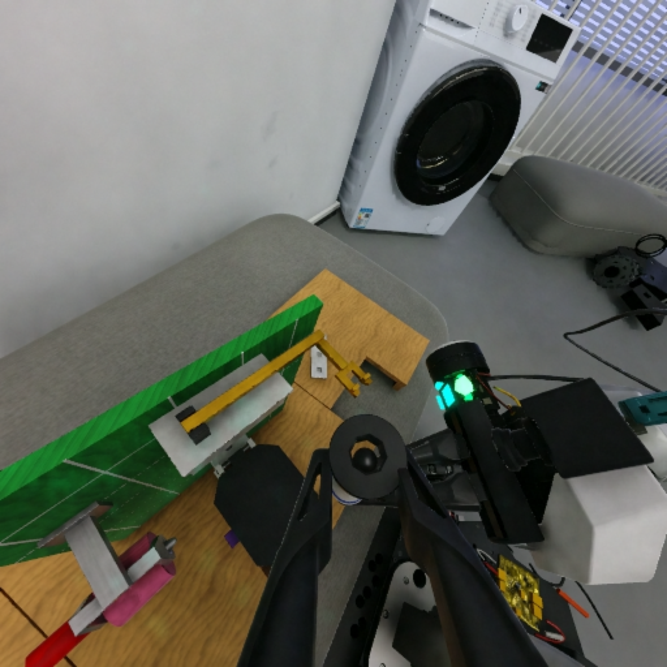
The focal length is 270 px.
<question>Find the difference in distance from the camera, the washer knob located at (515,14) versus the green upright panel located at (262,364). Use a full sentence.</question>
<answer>Behind the green upright panel located at (262,364), at a greater camera distance, sits the washer knob located at (515,14), by 22.6 inches.</answer>
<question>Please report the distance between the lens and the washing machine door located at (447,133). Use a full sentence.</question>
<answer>The washing machine door located at (447,133) sits 36.5 inches from the camera.</answer>
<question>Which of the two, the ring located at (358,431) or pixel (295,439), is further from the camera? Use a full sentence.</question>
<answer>Ranking the ring located at (358,431) and pixel (295,439) by depth, the farther comes out as pixel (295,439).</answer>
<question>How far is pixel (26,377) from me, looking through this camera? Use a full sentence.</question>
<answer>From the viewpoint of this photo, pixel (26,377) is 13.3 inches away.</answer>
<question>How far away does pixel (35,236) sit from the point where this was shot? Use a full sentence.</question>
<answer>The depth of pixel (35,236) is 15.9 inches.</answer>
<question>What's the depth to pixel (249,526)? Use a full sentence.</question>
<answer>The distance from the camera to pixel (249,526) is 9.3 inches.</answer>
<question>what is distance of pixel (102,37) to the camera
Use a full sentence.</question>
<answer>Pixel (102,37) has a depth from the camera of 13.4 inches.</answer>
